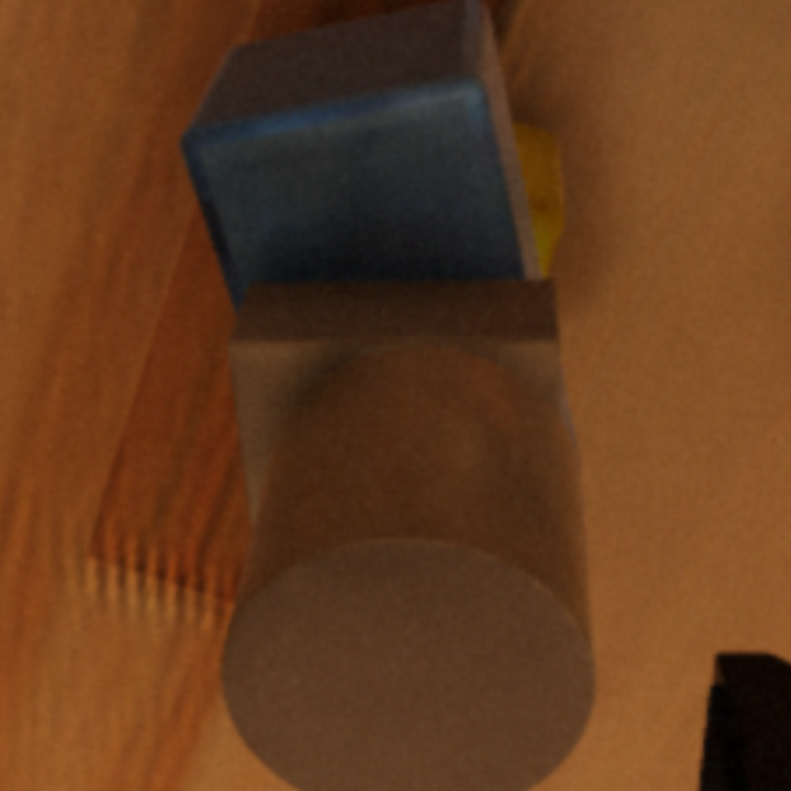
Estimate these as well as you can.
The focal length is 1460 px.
The width of the blue block at pixel (292, 173) is 3.3 cm.
